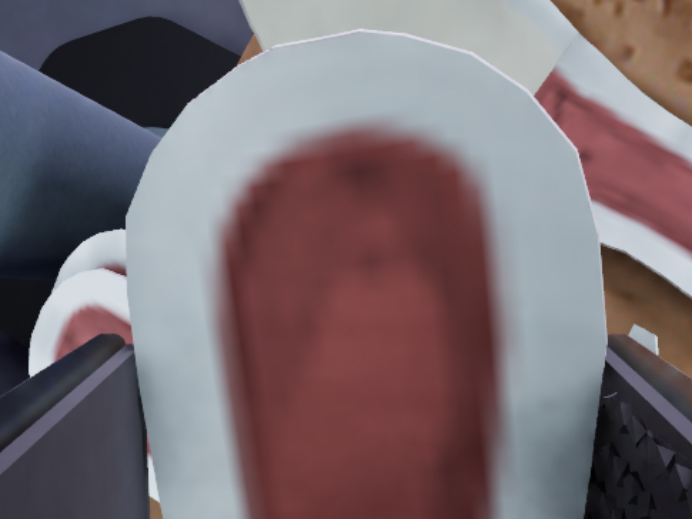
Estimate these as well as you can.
**Question:** i need the depth for the surface at <313, 197>
Say it as you would aloud.
**Answer:** ninety-three millimetres

**Question:** Of the two, the surface at <601, 123> and the surface at <581, 300>, which is closest to the camera?
**Answer:** the surface at <581, 300>

**Question:** Let me know the depth of the surface at <267, 201>. Say it as you would aloud.
**Answer:** ninety-four millimetres

**Question:** Is the camera more than 41 millimetres away from the insole near <357, 206>? (yes/no)
**Answer:** yes

**Question:** Can you measure the insole near <357, 206> to the surface at <267, 201>? Say it as you would aloud.
**Answer:** ten millimetres

